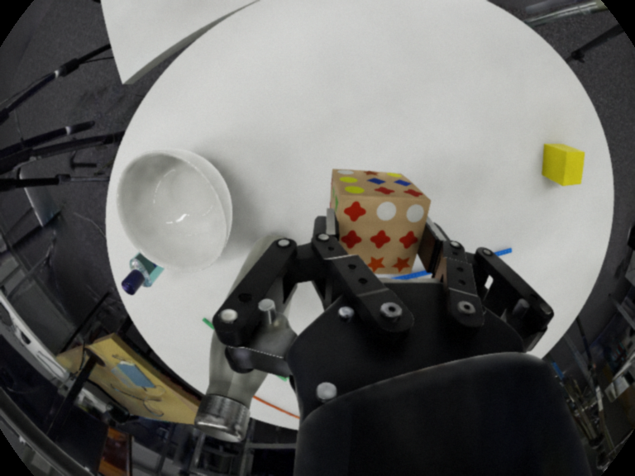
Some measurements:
From the camera's viewpoint, the closer of pixel column 345, row 230 and the yellow cube at pixel column 556, row 168 is pixel column 345, row 230.
The depth at the bowl at pixel column 189, row 220 is 326 mm.
From where the picture was taken, pixel column 88, row 145 is about 335 mm away.
Looking at pixel column 121, row 126 and pixel column 432, row 359, the one further back is pixel column 121, row 126.
Looking through the camera, pixel column 153, row 323 is about 474 mm away.
From where the picture was taken, pixel column 226, row 317 is about 74 mm away.
